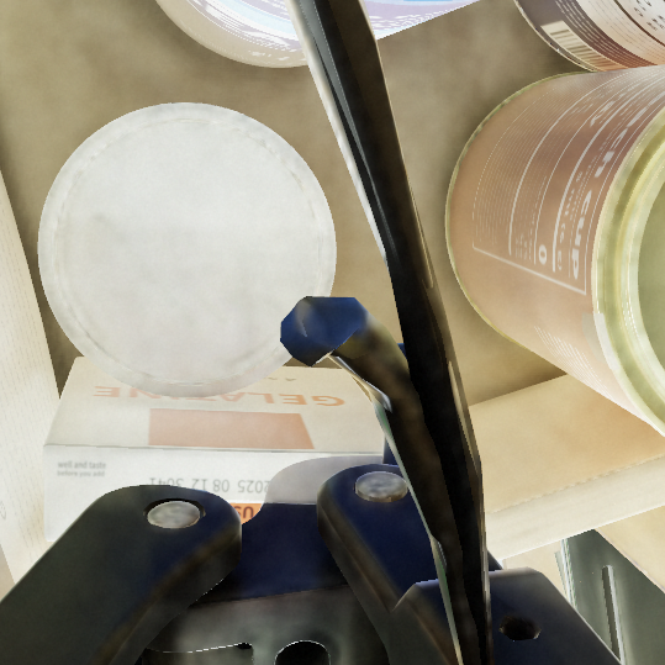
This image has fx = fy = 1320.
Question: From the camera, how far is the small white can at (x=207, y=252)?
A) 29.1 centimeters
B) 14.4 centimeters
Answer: A) 29.1 centimeters

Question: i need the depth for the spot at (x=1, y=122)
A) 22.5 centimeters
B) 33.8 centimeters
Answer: B) 33.8 centimeters

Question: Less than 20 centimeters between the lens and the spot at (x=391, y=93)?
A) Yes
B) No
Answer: B) No

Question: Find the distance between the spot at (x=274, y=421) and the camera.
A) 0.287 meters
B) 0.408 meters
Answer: A) 0.287 meters

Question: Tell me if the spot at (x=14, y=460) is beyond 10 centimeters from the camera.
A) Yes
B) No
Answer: A) Yes

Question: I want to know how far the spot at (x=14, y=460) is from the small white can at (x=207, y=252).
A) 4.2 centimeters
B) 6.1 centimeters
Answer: B) 6.1 centimeters

